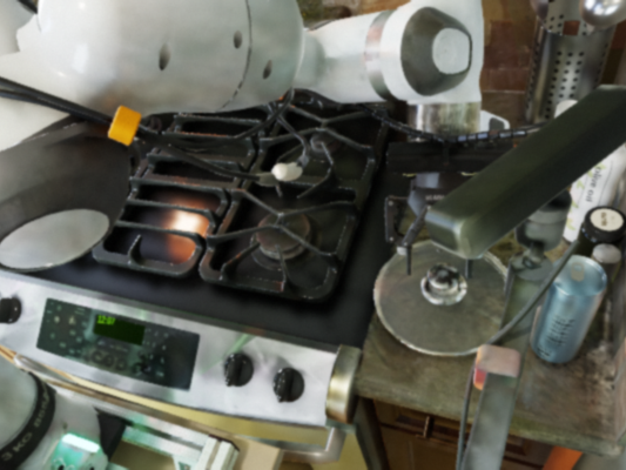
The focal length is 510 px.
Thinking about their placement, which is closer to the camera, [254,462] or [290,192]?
[254,462]

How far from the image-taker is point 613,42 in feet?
2.807

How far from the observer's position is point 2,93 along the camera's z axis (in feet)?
0.937

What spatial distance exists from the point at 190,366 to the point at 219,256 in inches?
7.27

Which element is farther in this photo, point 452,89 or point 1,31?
point 452,89

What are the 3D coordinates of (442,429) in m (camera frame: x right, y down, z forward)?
(0.197, 0.297, 0.784)

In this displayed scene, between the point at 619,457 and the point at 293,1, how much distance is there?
594mm

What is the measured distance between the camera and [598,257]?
2.085 ft

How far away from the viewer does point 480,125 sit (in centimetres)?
61.5

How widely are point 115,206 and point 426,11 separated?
1.203 feet

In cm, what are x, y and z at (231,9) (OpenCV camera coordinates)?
(-5.2, -14.5, 32.8)

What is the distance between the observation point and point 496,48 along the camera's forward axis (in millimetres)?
925

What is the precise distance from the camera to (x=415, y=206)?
66.0cm

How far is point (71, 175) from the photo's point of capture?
29.0 centimetres

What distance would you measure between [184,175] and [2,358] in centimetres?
48.7

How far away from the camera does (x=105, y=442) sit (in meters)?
0.729

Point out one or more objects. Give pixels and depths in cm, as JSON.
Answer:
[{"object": "stove knob", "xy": [295, 385], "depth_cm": 69.7}, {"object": "grate", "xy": [213, 276], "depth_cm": 79.3}]

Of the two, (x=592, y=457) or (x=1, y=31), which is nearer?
(x=1, y=31)
